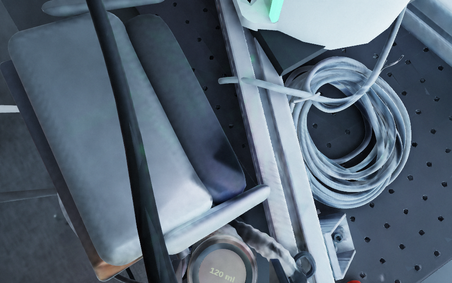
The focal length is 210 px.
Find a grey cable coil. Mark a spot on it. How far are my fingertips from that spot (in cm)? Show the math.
Where the fingertips would meet: at (225, 265), depth: about 16.4 cm
Grey cable coil: at (368, 101), depth: about 20.6 cm
Ahead = object depth - fingertip depth = 20.6 - 16.4 = 4.2 cm
Right of the fingertips: about 14.0 cm
Down from the fingertips: about -13.7 cm
Total distance = sqrt(ahead^2 + right^2 + down^2) = sqrt(4.2^2 + 14.0^2 + (-13.7)^2) = 20.0 cm
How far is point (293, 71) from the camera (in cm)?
22.8
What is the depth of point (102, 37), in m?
0.062
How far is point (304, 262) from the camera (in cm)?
18.9
